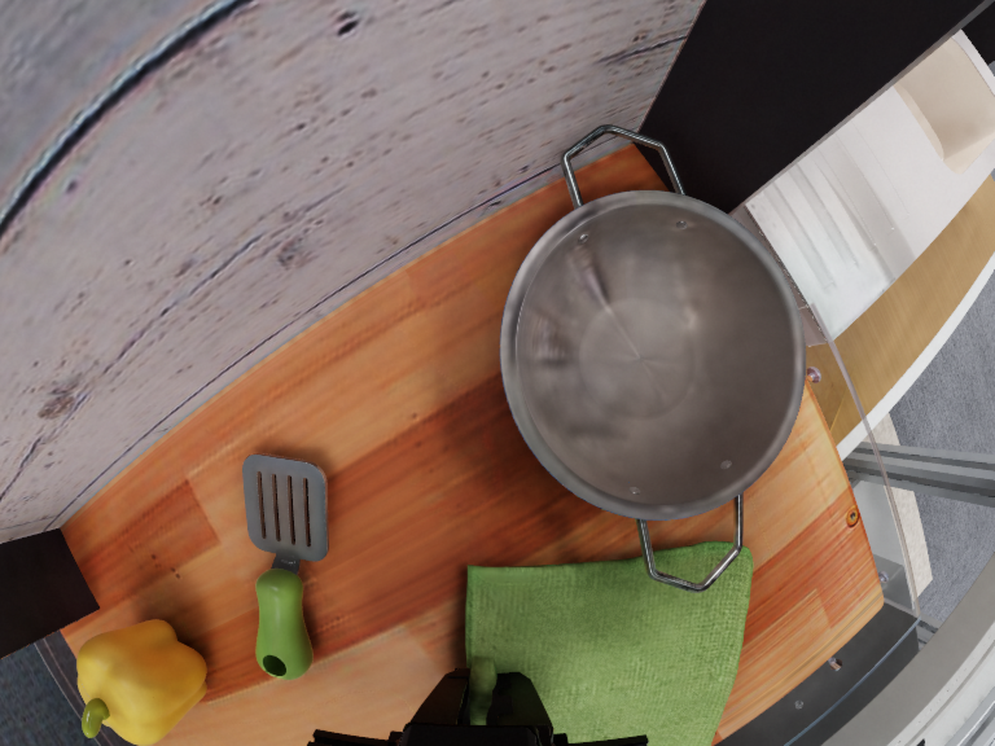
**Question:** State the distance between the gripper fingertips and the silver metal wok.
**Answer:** The fingertips are 0.142 meters from the silver metal wok.

